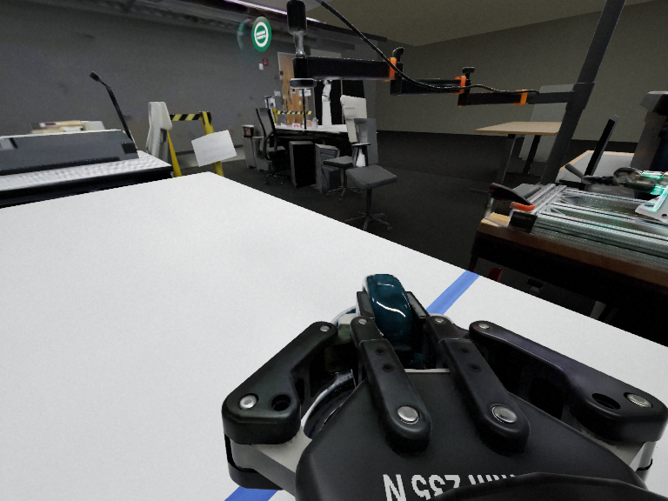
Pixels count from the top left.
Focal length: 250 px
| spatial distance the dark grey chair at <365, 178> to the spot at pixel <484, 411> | 2063 millimeters |
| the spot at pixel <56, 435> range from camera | 243 millimeters |
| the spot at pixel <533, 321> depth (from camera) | 348 millimeters |
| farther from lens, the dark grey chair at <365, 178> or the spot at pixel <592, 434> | the dark grey chair at <365, 178> |
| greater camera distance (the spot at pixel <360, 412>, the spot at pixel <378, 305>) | the spot at pixel <378, 305> |
